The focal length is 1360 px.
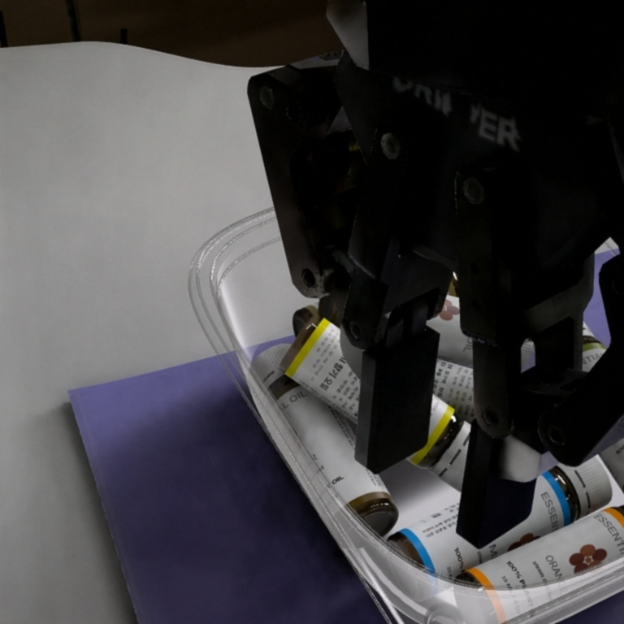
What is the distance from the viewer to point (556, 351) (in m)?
0.322

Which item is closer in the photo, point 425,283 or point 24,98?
point 425,283

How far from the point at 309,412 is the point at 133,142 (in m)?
0.187

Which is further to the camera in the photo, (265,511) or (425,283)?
(265,511)

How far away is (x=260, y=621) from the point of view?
17.60 inches

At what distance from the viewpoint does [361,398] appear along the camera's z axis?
35.4 cm

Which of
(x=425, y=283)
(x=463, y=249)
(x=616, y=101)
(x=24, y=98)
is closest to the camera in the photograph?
(x=616, y=101)

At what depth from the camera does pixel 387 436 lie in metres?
0.359

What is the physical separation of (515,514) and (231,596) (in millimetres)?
140

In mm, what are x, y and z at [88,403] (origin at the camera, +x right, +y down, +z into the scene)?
(-82, 34, 501)

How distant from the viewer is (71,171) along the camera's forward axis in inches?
23.14

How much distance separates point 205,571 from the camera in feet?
1.504

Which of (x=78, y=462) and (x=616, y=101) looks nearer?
(x=616, y=101)

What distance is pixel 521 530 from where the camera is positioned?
1.462 ft

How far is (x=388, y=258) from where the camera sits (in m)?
0.319

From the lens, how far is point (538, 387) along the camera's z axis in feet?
1.017

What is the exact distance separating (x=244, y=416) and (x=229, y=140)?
0.153 meters

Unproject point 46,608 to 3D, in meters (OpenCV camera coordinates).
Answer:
(-0.088, 0.098, 0.451)

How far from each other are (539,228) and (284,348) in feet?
0.704

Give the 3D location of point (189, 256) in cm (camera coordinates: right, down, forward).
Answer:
(-5.0, -2.3, 55.6)

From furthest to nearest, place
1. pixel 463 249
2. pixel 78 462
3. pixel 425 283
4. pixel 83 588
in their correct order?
pixel 78 462 → pixel 83 588 → pixel 425 283 → pixel 463 249

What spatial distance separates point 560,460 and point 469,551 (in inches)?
5.73

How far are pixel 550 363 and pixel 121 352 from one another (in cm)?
23.7
